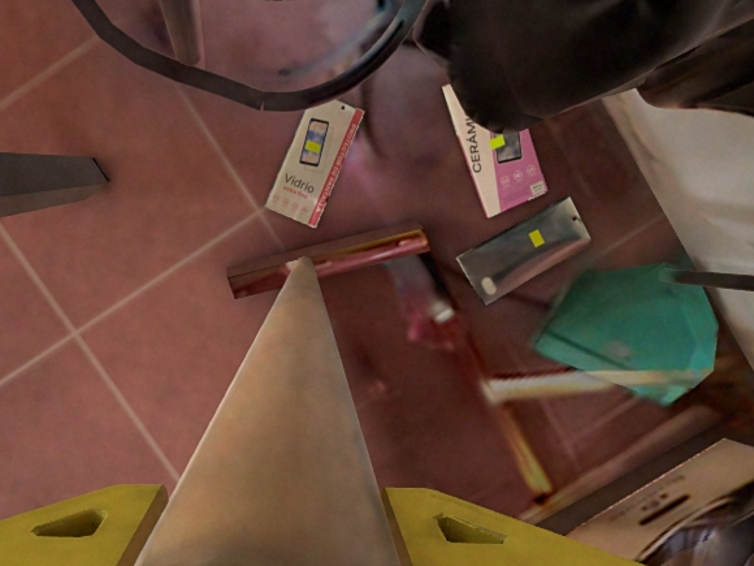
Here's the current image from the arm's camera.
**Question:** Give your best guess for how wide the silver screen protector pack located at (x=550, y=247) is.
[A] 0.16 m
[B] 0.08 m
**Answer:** [B] 0.08 m

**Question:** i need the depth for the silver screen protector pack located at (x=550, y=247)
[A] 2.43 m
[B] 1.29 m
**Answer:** [B] 1.29 m

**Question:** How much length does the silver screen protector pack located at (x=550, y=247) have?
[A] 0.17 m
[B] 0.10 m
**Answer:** [A] 0.17 m

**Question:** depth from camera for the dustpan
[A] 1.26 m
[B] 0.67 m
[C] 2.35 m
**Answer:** [A] 1.26 m

